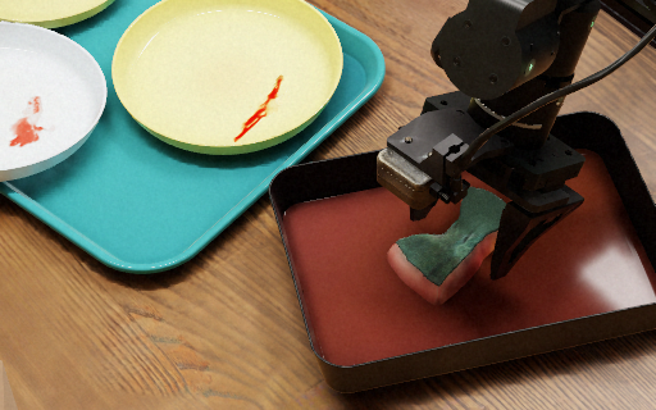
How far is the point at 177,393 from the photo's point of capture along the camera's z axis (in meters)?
1.10

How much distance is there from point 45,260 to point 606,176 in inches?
16.73

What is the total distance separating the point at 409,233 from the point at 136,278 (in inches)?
7.98

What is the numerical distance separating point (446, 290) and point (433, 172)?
0.453ft

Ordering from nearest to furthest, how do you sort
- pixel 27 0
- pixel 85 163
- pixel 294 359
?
1. pixel 294 359
2. pixel 85 163
3. pixel 27 0

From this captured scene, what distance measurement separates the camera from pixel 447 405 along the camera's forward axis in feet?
3.57

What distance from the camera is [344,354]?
3.623ft

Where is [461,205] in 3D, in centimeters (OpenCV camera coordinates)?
(9.8, 0.0, 116.8)

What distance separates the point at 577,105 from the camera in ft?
4.16

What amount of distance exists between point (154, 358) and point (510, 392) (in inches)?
9.81

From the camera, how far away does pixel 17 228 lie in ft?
3.93

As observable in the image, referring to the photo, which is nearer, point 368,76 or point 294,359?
point 294,359

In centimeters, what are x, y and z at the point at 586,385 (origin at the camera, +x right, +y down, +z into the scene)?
(17.8, 12.4, 109.6)

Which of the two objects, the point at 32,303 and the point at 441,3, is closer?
the point at 32,303

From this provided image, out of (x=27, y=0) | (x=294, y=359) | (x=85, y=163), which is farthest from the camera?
(x=27, y=0)

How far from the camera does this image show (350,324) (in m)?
1.12

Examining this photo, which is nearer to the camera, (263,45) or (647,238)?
(647,238)

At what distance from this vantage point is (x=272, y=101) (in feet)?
4.15

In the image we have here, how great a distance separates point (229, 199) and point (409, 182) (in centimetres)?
22.2

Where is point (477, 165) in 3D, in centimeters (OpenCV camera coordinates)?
(10.0, -2.6, 106.5)

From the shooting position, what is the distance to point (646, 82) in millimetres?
1282

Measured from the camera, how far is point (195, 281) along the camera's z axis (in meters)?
1.16

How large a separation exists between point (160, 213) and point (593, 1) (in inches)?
14.43
